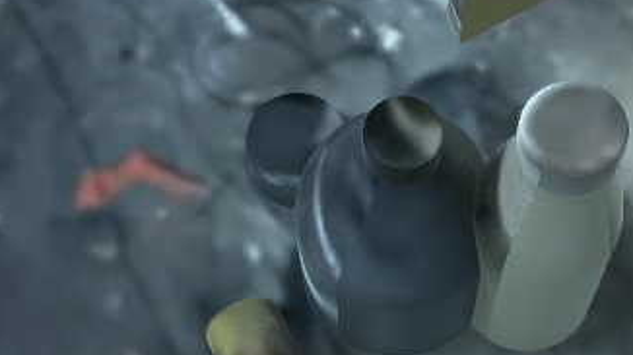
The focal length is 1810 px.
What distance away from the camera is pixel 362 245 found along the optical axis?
56.1 centimetres

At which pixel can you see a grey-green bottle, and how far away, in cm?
(538, 291), 56.9 cm

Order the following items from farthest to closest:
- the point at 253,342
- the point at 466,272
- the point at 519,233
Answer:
the point at 253,342 → the point at 466,272 → the point at 519,233

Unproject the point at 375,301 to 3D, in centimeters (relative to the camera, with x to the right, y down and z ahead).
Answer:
(1.9, 4.0, 57.9)

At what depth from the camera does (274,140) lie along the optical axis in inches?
25.74

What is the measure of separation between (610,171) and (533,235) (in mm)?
42

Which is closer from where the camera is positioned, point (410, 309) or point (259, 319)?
point (410, 309)

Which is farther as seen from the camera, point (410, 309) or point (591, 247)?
point (410, 309)

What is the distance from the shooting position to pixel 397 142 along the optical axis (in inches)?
20.52

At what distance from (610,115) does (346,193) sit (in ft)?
0.304

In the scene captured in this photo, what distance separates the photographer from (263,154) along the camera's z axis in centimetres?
65.2

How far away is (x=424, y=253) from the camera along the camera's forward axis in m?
0.560

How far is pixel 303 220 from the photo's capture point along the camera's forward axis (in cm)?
58.1

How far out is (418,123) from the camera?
52.3 centimetres

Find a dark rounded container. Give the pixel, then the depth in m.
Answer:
(366, 227), 0.556 m

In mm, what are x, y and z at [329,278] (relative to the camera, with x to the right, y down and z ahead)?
(4, 32, 583)

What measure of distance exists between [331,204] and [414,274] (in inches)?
1.34

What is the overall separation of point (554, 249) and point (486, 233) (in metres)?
0.025

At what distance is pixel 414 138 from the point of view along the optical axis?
522 mm
